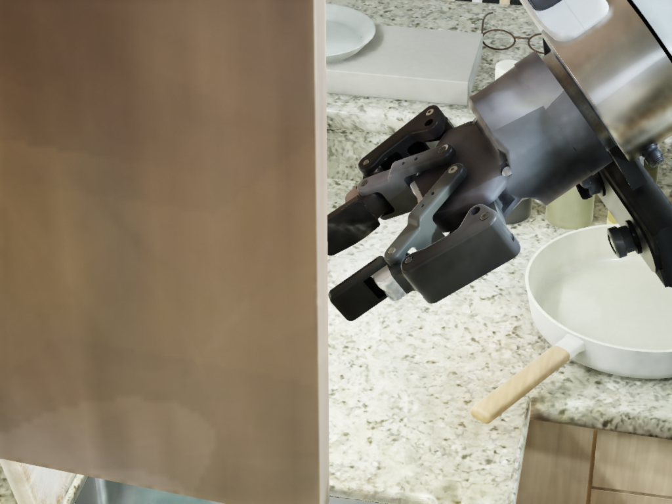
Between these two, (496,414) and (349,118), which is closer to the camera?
(496,414)

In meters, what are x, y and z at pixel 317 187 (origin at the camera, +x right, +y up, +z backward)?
(-0.009, 0.031, -0.786)

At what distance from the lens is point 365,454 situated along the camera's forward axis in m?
1.864

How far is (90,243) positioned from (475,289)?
1.342 m

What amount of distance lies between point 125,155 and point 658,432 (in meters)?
1.259

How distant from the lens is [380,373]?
6.540 feet

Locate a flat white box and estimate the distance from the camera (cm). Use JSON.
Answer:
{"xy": [396, 61], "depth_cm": 235.5}

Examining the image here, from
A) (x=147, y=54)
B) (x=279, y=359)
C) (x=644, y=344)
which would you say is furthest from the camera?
(x=644, y=344)

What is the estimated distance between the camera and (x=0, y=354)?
2.954ft

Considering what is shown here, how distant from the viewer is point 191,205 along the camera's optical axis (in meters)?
0.810

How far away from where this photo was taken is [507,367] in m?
2.002

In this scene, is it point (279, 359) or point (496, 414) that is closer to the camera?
point (279, 359)

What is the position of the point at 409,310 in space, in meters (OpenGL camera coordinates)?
(0.094, -0.075, -2.106)

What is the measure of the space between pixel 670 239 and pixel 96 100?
319 millimetres

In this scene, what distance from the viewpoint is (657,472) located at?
201.4 centimetres

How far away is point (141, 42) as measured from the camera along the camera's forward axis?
76.8 centimetres

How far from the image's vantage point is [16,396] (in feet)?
2.999

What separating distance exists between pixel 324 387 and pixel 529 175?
158 mm
